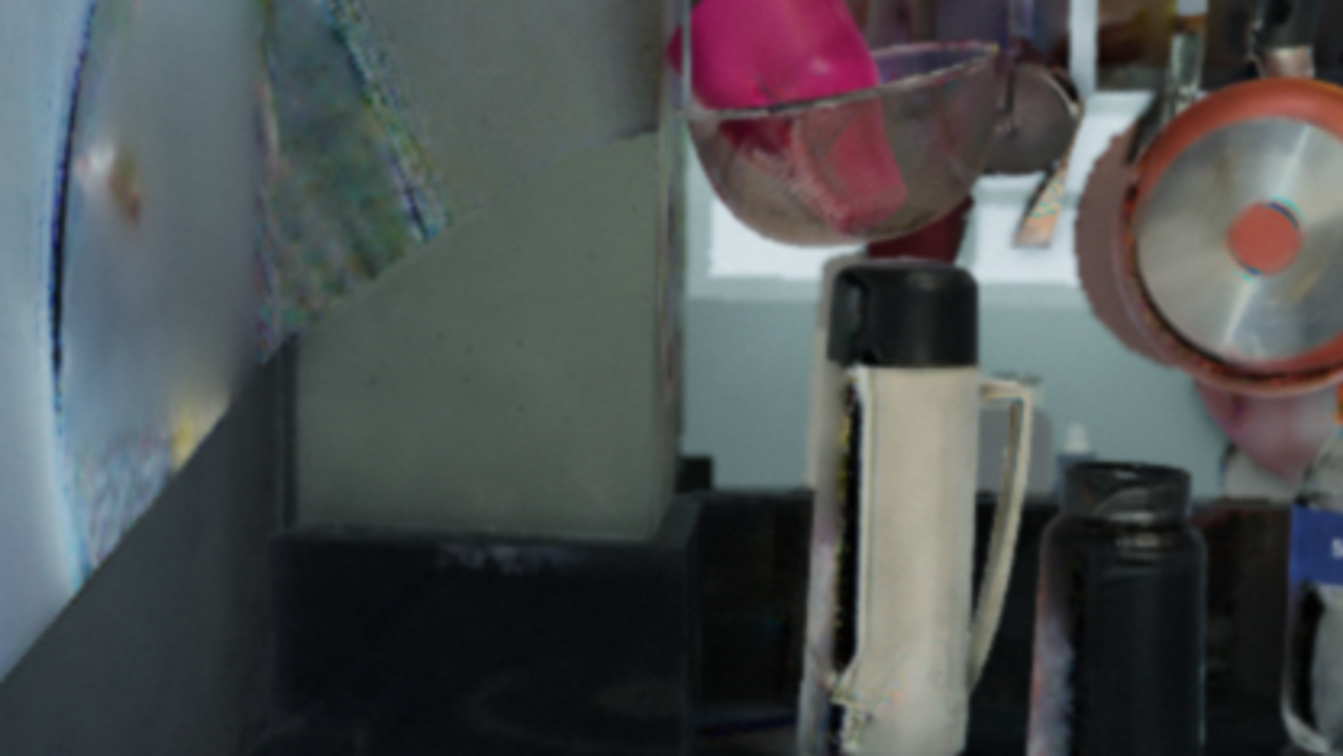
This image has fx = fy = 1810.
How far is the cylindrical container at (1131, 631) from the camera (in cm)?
78.8
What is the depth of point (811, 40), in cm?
87.8
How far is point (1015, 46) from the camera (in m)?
0.979
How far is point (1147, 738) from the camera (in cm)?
78.7
